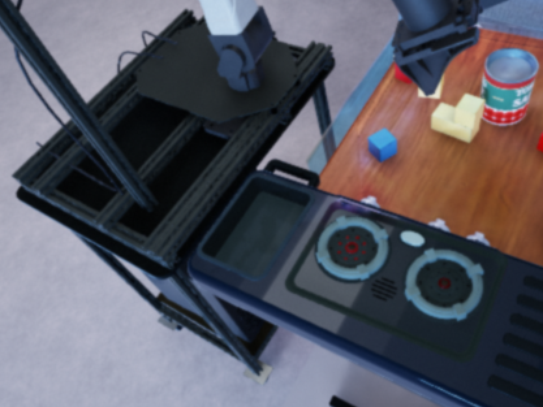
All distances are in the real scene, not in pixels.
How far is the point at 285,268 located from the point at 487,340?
0.769 feet

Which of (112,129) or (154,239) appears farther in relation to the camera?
(112,129)

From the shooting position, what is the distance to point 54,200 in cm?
81.7

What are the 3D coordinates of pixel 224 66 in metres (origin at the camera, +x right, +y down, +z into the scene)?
(-0.070, -0.205, 0.763)

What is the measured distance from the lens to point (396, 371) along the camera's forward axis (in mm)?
497

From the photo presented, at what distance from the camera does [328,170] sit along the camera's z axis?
0.713m

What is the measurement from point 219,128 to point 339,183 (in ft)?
0.768

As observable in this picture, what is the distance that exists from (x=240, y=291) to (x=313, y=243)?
0.104 meters

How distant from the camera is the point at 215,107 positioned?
80.2 cm

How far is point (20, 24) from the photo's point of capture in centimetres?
53.0

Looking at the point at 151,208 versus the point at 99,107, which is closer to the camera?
the point at 151,208

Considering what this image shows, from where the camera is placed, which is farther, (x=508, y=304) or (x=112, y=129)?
(x=112, y=129)

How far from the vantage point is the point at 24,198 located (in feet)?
2.840

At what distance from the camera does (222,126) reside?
81.5cm

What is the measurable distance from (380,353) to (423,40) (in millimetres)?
356

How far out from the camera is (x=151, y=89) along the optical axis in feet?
2.824

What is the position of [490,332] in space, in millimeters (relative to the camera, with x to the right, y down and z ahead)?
(223, 132, 491)
